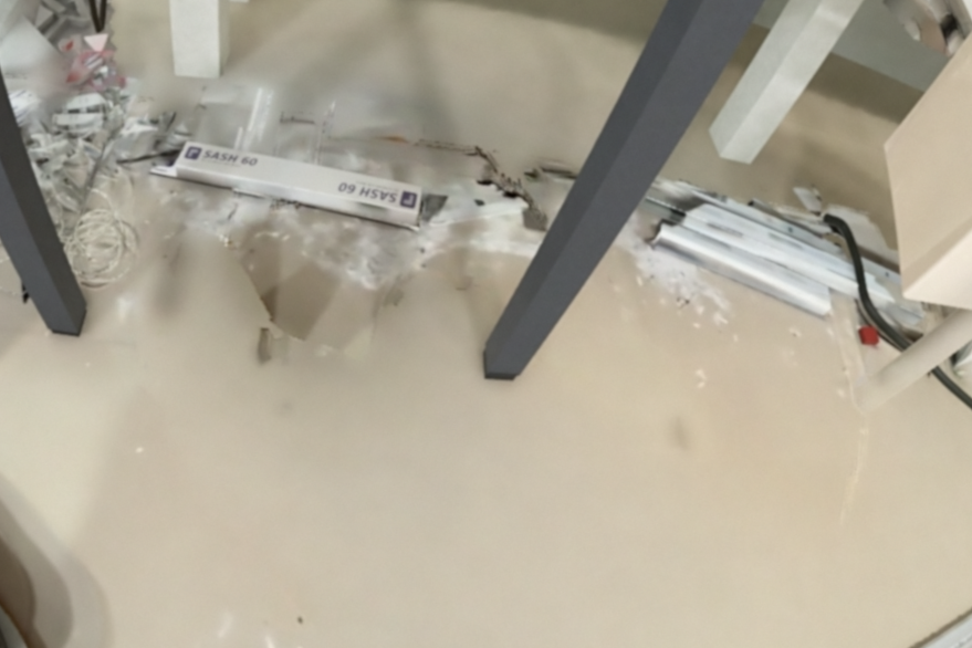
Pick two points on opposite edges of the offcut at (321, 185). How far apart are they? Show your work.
Real size: about 35.1 cm
Edges: (179, 156), (418, 206)
Apparent size = sqrt((418 - 179)^2 + (206 - 156)^2) = 244 px
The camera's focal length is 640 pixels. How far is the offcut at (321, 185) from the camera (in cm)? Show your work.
Depth = focal length * real size / apparent size = 640 * 35.1 / 244 = 92.1 cm
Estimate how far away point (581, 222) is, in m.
0.54
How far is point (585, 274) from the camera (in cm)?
59.9
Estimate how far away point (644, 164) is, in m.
0.48
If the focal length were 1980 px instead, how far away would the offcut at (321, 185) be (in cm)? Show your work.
Depth = focal length * real size / apparent size = 1980 * 35.1 / 244 = 284.8 cm
